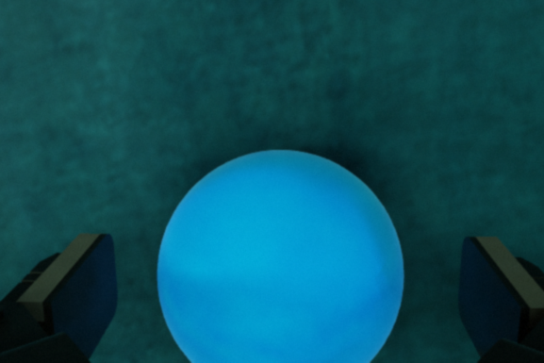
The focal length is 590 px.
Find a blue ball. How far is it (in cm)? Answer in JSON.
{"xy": [262, 261], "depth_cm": 12.1}
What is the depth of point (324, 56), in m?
0.168
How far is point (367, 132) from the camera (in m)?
0.173
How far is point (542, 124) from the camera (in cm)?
17.1
